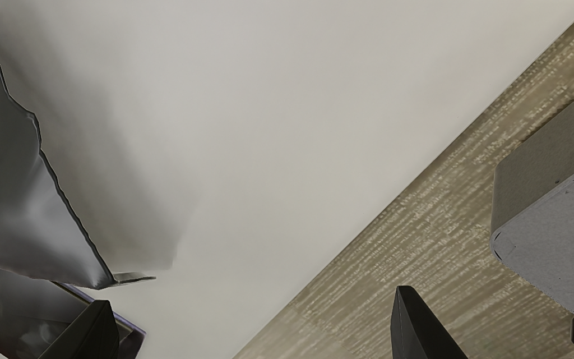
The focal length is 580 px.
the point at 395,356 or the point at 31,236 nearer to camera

point at 395,356

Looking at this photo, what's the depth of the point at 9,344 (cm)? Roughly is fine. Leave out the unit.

46

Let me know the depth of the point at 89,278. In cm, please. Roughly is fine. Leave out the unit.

29

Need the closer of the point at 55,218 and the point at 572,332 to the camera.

point at 55,218

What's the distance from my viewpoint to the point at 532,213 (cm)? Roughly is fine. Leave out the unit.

85

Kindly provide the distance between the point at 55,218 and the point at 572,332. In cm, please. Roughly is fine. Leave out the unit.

125

